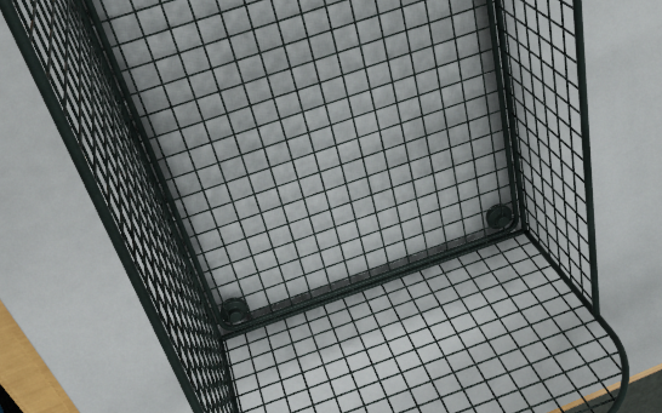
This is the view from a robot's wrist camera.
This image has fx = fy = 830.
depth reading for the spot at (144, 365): 50.9 cm
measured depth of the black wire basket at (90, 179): 25.4 cm
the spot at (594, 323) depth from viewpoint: 59.5 cm
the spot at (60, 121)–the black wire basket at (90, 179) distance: 2.1 cm
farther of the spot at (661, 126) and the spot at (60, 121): the spot at (661, 126)
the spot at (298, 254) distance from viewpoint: 48.4 cm
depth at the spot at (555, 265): 48.5 cm
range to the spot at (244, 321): 50.2 cm
